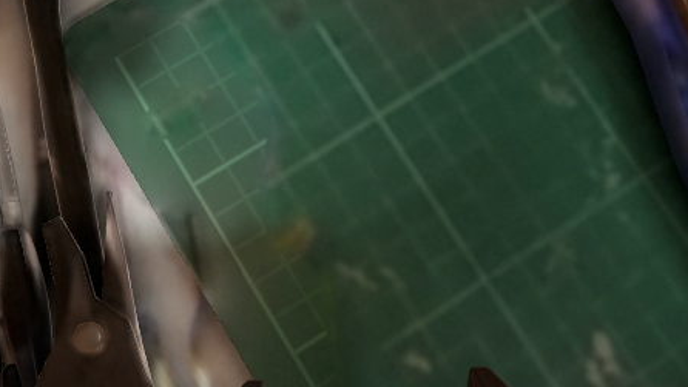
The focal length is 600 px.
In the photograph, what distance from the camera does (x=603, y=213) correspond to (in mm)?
157

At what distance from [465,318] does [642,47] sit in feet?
0.271

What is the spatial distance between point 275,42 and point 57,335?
8.9 centimetres

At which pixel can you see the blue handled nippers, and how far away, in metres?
(101,372), 0.135 metres

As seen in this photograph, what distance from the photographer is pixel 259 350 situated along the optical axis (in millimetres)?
149

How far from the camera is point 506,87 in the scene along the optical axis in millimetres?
158

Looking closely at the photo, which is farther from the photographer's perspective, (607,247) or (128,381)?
(607,247)

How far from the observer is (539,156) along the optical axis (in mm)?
157

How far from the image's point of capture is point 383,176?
0.507ft

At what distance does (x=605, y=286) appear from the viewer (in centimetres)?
15.5

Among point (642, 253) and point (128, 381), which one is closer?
point (128, 381)

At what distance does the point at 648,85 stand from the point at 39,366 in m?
0.168

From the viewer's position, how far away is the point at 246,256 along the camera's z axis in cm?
15.1

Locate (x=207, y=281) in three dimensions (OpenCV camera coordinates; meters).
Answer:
(-0.034, 0.022, 0.150)

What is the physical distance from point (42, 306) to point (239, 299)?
0.048 meters

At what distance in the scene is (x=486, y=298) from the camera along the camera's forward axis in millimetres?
153

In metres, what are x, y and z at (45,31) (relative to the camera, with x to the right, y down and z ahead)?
(-0.077, -0.042, 0.148)
